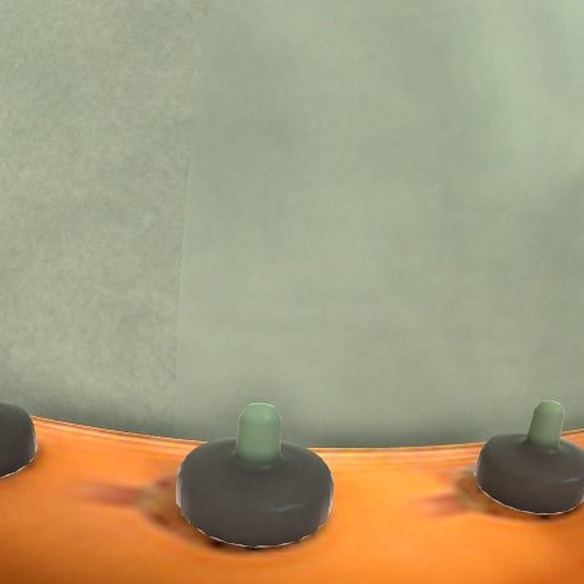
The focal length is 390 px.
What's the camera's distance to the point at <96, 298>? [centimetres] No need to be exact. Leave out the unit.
12
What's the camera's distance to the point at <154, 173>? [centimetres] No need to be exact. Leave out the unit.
12
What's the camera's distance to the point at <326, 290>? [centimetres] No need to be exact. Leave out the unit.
12
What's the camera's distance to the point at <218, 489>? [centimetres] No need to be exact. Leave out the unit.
7
